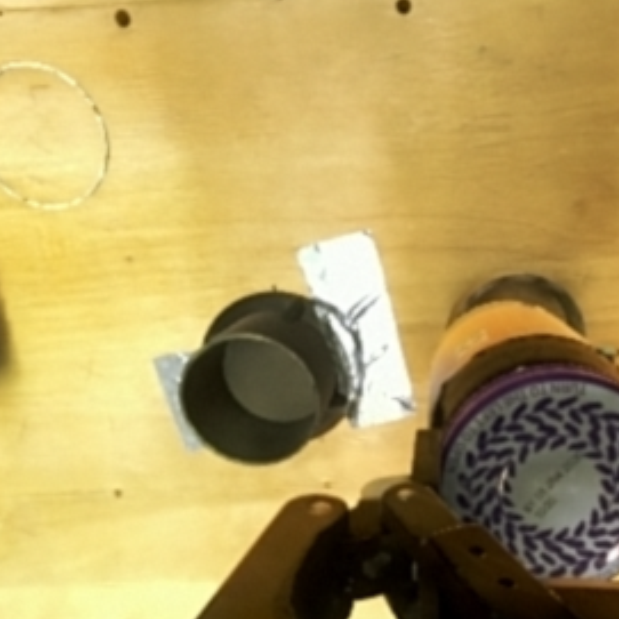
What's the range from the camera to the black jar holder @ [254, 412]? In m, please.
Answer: 0.386 m
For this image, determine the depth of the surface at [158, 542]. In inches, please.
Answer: 16.7 in
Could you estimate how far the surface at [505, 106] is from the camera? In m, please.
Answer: 0.324 m
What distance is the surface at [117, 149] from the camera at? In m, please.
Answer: 0.383 m
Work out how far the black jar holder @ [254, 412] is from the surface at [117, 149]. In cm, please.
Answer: 18.0 cm
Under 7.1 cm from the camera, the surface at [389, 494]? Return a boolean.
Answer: false
